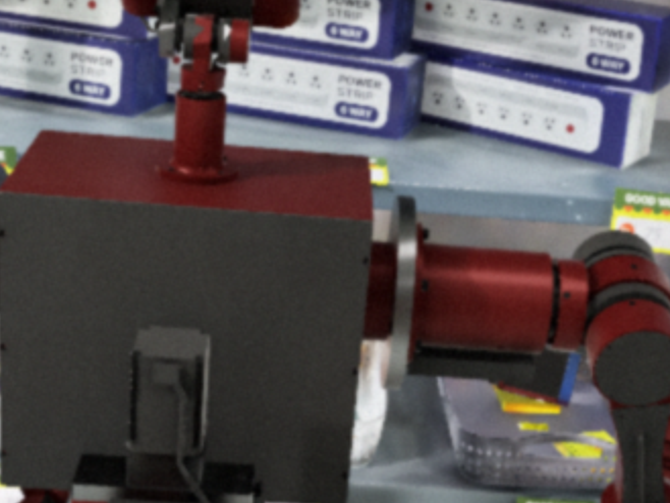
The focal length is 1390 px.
Looking through the camera, the spot at x=282, y=194 is about 117.8 centimeters away.
From the lens, the spot at x=479, y=284 is about 121.3 centimeters away.
The z-distance from the camera to the spot at x=620, y=341 is 116.7 centimeters.
The spot at x=243, y=241 has a depth from the camera of 113.9 centimeters.
The z-distance from the camera to the spot at x=294, y=318 is 116.4 centimeters.
